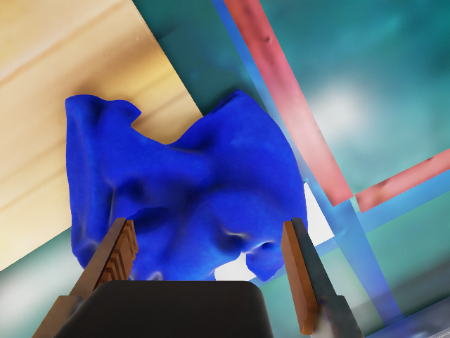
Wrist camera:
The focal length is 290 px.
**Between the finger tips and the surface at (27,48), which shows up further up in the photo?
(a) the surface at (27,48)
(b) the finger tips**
a

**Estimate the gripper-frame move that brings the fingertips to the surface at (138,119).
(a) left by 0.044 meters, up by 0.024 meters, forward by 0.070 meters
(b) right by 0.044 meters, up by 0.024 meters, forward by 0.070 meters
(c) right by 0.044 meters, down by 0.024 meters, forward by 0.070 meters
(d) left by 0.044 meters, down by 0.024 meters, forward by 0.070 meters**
a

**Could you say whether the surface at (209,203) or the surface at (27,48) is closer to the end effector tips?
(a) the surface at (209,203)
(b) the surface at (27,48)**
a

